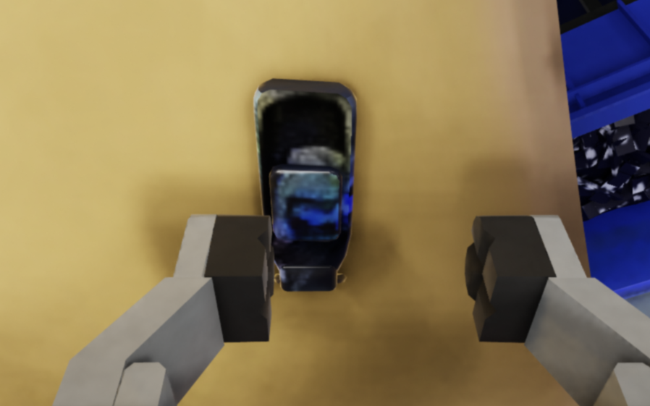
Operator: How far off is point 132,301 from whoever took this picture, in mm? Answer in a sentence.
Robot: Point 132,301 appears at a camera distance of 179 millimeters.
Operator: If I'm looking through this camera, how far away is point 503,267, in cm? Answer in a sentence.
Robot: Point 503,267 lies at roughly 9.8 centimeters from the camera.
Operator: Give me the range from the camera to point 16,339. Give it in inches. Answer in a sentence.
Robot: In this image, the depth of point 16,339 is roughly 7.6 inches.
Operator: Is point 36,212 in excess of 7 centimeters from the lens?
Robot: yes
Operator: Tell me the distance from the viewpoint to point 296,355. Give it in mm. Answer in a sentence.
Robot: In camera coordinates, point 296,355 has a depth of 197 millimeters.
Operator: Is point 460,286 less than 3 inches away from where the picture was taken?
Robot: no
